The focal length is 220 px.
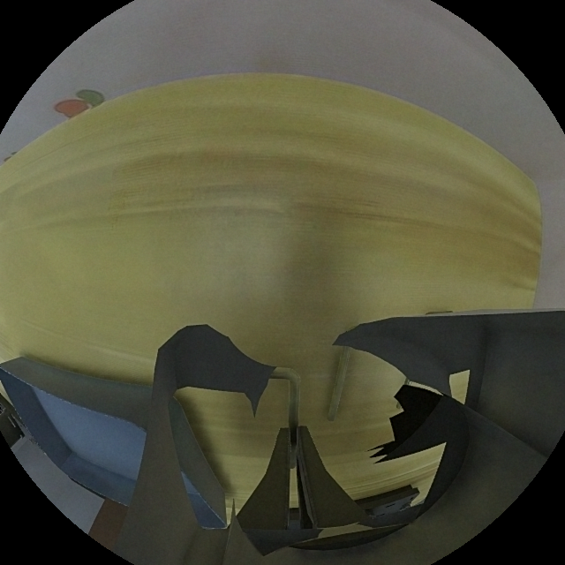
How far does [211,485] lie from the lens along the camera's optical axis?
0.119m

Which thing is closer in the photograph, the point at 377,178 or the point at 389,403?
the point at 377,178

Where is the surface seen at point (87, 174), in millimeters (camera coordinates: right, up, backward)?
(-129, 72, -92)

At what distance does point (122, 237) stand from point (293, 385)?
12.2cm

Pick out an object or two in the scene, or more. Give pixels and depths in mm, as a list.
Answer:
- hex key [343, 368]: 117 mm

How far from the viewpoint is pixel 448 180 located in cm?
10.4

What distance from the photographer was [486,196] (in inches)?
4.21

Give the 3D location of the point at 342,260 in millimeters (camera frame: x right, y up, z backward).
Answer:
(32, 11, -111)

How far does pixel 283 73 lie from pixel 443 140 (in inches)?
4.44

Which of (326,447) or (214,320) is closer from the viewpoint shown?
(214,320)

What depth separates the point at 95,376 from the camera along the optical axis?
119 mm

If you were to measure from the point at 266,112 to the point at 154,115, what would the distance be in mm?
69

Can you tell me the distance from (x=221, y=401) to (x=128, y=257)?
0.106m

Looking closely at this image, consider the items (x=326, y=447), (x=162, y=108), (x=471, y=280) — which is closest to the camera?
(x=162, y=108)

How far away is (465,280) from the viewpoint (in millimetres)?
118

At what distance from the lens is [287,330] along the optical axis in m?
0.117

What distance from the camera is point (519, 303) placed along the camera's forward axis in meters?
0.127

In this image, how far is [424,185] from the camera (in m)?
0.105
